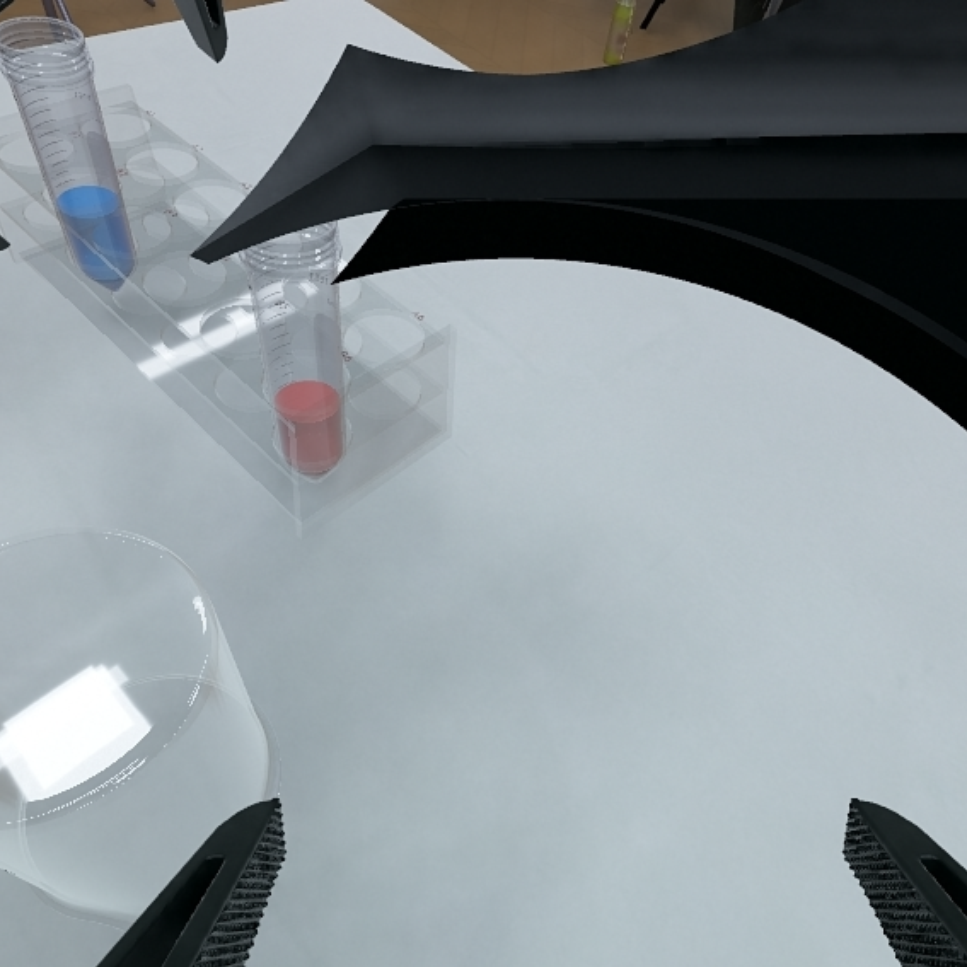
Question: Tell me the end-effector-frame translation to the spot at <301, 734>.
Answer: left: 8.1 cm, down: 6.2 cm and forward: 11.7 cm

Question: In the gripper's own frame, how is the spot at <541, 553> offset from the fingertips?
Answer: right: 0.3 cm, down: 2.3 cm and forward: 18.8 cm

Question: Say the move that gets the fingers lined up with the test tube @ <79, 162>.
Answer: left: 18.2 cm and up: 13.2 cm

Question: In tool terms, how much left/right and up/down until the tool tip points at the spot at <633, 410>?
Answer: right: 5.1 cm and up: 2.5 cm

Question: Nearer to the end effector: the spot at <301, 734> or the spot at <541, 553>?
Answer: the spot at <301, 734>

